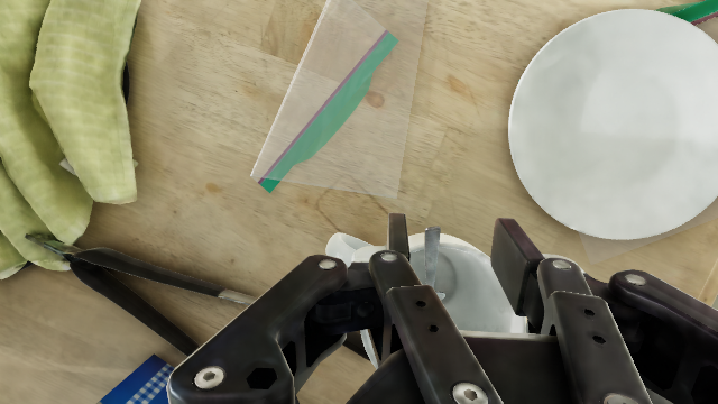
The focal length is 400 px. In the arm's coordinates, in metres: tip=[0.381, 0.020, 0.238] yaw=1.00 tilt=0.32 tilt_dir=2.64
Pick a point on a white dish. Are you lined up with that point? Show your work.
White dish: at (576, 141)
Where the gripper would land: (416, 205)
Gap right in the image ≈ 0.122 m
Gap up in the image ≈ 0.057 m
Image right, in the arm's axes = (cos(yaw), sin(yaw)) = (cos(1.00), sin(1.00)) = (0.540, 0.841)
Image up, in the arm's axes = (-sin(yaw), cos(yaw)) = (-0.841, 0.540)
Move = gap right · image right + gap up · image up = 0.122 · (0.540, 0.841) + 0.057 · (-0.841, 0.540) = (0.018, 0.133) m
Goal = tip + move = (0.381, 0.020) + (0.018, 0.133) = (0.399, 0.153) m
Length of the move = √(0.018² + 0.133²) = 0.134 m
Lined up (within 0.02 m)? 0.134 ≥ 0.02, so no
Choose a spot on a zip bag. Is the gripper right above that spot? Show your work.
Zip bag: at (313, 130)
Where the gripper would land: (416, 205)
Gap right in the image ≈ -0.088 m
Gap up in the image ≈ 0.059 m
Image right, in the arm's axes = (cos(yaw), sin(yaw)) = (cos(1.00), sin(1.00)) = (0.540, 0.841)
Image up, in the arm's axes = (-sin(yaw), cos(yaw)) = (-0.841, 0.540)
Move = gap right · image right + gap up · image up = -0.088 · (0.540, 0.841) + 0.059 · (-0.841, 0.540) = (-0.097, -0.042) m
Goal = tip + move = (0.381, 0.020) + (-0.097, -0.042) = (0.284, -0.022) m
Length of the move = √((-0.097)² + (-0.042)²) = 0.106 m
Lined up (within 0.02 m)? 0.106 ≥ 0.02, so no
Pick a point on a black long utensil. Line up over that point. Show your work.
Black long utensil: at (84, 268)
Where the gripper would land: (416, 205)
Gap right in the image ≈ -0.276 m
Gap up in the image ≈ -0.064 m
Image right, in the arm's axes = (cos(yaw), sin(yaw)) = (cos(1.00), sin(1.00)) = (0.540, 0.841)
Image up, in the arm's axes = (-sin(yaw), cos(yaw)) = (-0.841, 0.540)
Move = gap right · image right + gap up · image up = -0.276 · (0.540, 0.841) + (-0.064) · (-0.841, 0.540) = (-0.095, -0.267) m
Goal = tip + move = (0.381, 0.020) + (-0.095, -0.267) = (0.286, -0.247) m
Length of the move = √((-0.095)² + (-0.267)²) = 0.283 m
Lined up to begin with (within 0.02 m)? 0.283 ≥ 0.02, so no
